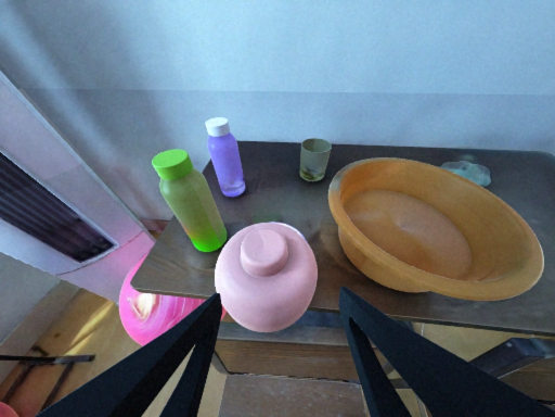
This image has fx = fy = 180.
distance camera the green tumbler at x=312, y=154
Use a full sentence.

The distance between the lens and the green tumbler at x=312, y=154 is 0.469 metres.

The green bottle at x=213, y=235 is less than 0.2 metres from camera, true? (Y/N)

N

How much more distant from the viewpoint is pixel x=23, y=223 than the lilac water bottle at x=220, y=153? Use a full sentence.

Seen from the camera, pixel x=23, y=223 lies further off than the lilac water bottle at x=220, y=153 by about 0.157 metres.

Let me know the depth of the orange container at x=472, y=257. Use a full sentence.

The photo places the orange container at x=472, y=257 at a depth of 0.307 metres.

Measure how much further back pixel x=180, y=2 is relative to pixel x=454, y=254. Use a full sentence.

The camera's distance to pixel x=180, y=2 is greater than its distance to pixel x=454, y=254 by 0.180 metres.

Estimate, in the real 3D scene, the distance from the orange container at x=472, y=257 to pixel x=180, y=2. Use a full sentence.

As the crow flies, the orange container at x=472, y=257 to pixel x=180, y=2 is 0.911 metres.

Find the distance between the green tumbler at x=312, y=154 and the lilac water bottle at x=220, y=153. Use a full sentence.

The vector from the green tumbler at x=312, y=154 to the lilac water bottle at x=220, y=153 has a length of 0.233 metres.

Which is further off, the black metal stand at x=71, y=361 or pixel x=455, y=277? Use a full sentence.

From the camera's viewpoint, the farther of the black metal stand at x=71, y=361 and pixel x=455, y=277 is the black metal stand at x=71, y=361.

